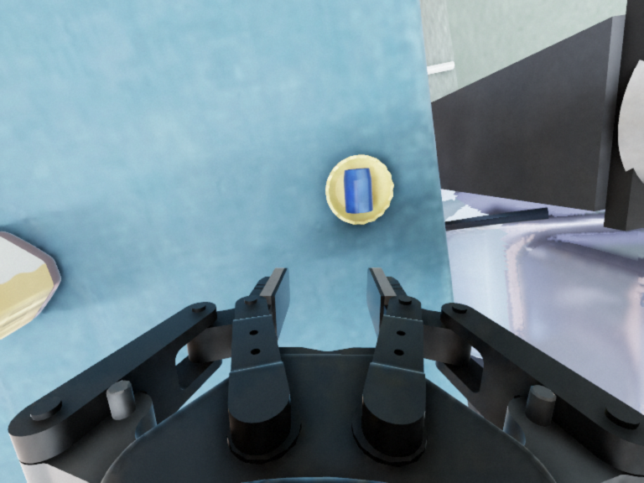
Given the surface at [447, 386] and the surface at [418, 345], return the one closer to the camera.
Answer:
The surface at [418, 345]
what depth is the surface at [315, 45] at
Answer:
About 186 millimeters
Which object has the greater depth, the surface at [63, 306] or the surface at [15, 93]?
Answer:
The surface at [63, 306]
How far away does the surface at [396, 21] sit from the point where this was shot?
Answer:
About 187 millimeters
Roughly how far is the surface at [447, 386] from the surface at [640, 5] in the actual scene?
Answer:
About 319 millimeters
distance camera the surface at [640, 5]
Answer:
About 192 millimeters
